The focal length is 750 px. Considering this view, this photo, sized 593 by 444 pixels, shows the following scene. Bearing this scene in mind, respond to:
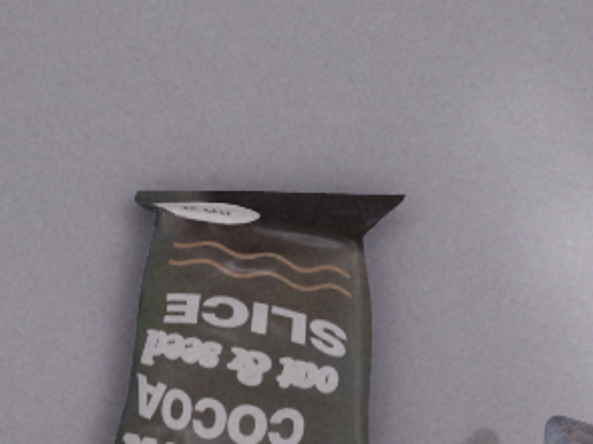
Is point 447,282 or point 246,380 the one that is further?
point 447,282

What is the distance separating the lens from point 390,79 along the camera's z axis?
247mm

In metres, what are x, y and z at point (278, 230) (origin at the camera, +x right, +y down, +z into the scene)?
(-0.005, 0.002, 0.209)

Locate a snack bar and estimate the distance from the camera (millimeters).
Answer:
[224,392], 194 millimeters

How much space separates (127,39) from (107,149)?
0.135 ft

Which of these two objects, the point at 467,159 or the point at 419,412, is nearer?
the point at 419,412

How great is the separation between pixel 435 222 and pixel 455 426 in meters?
0.057

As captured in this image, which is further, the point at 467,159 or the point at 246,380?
the point at 467,159

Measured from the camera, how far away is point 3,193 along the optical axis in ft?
0.717

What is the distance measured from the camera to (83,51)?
0.781 ft

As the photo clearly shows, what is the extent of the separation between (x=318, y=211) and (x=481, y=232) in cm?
5.1

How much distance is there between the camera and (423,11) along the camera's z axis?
0.258 metres

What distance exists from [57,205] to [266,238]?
0.212ft

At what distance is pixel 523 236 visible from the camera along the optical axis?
0.234 meters

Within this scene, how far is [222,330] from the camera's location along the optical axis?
0.653 ft

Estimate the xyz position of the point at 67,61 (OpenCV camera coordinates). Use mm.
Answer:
(-75, -53, 236)

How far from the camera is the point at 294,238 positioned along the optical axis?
209 millimetres

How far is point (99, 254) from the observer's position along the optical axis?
216 mm
